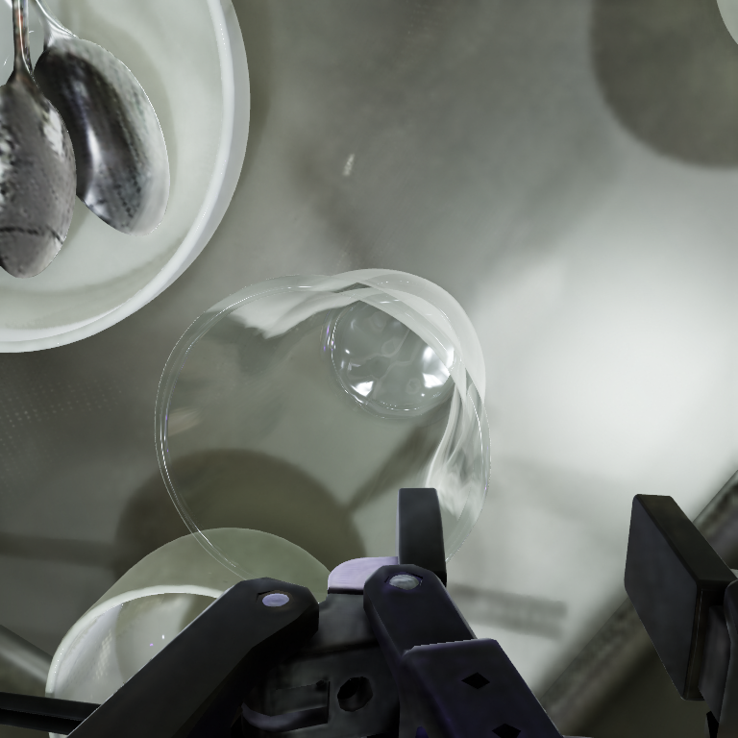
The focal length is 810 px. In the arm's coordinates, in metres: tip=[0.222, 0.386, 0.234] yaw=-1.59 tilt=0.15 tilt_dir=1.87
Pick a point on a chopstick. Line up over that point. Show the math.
Chopstick: pixel (55, 704)
Going straight down, the gripper lands at: (520, 349)
Offset right in the picture: about -0.148 m
Offset up in the picture: about -0.112 m
Picture right, in the arm's axes = (cos(yaw), sin(yaw)) = (cos(-1.59), sin(-1.59)) = (-0.019, -1.000)
Picture up, in the arm's axes = (-sin(yaw), cos(yaw)) = (1.000, -0.019)
Move = offset right * picture right + offset up * picture up = -0.148 * (-0.019, -1.000) + (-0.112) * (1.000, -0.019) = (-0.109, 0.150) m
Goal = tip + move = (0.222, 0.386) + (-0.109, 0.150) = (0.113, 0.536) m
Distance to move = sqrt((-0.109)^2 + 0.150^2) = 0.185 m
Lined up before the move (within 0.02 m)? 0.185 >= 0.02, so no
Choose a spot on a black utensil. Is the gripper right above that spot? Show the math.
Black utensil: pixel (36, 721)
Going straight down, the gripper lands at: (520, 349)
Offset right in the picture: about -0.154 m
Offset up in the picture: about -0.118 m
Picture right, in the arm's axes = (cos(yaw), sin(yaw)) = (cos(-1.59), sin(-1.59)) = (-0.019, -1.000)
Picture up, in the arm's axes = (-sin(yaw), cos(yaw)) = (1.000, -0.019)
Move = offset right * picture right + offset up * picture up = -0.154 * (-0.019, -1.000) + (-0.118) * (1.000, -0.019) = (-0.115, 0.156) m
Goal = tip + move = (0.222, 0.386) + (-0.115, 0.156) = (0.107, 0.542) m
Distance to move = sqrt((-0.115)^2 + 0.156^2) = 0.194 m
Lined up (within 0.02 m)? 0.194 >= 0.02, so no
